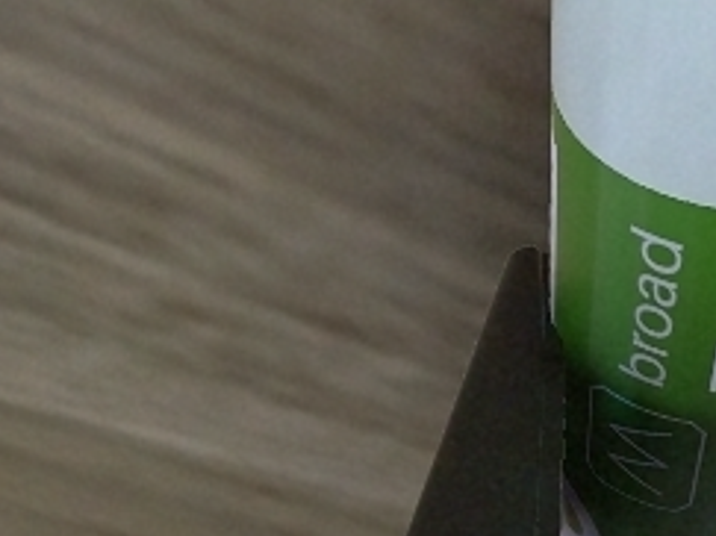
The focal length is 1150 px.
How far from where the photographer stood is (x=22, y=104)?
0.09 m

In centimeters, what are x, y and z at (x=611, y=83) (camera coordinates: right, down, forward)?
(1.0, -0.7, 4.6)

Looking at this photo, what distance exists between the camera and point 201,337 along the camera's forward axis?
4.09 inches

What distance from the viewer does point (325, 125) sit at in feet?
0.29

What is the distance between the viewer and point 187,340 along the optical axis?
10.4 cm

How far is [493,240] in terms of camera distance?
0.10m

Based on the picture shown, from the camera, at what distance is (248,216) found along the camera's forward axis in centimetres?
9.5

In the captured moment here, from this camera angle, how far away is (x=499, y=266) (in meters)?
0.10

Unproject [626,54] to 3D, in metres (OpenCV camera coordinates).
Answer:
(0.011, -0.008, 0.044)

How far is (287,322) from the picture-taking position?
0.10 metres

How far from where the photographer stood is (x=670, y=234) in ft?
0.16

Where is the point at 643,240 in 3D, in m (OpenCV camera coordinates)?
(0.013, -0.001, 0.050)
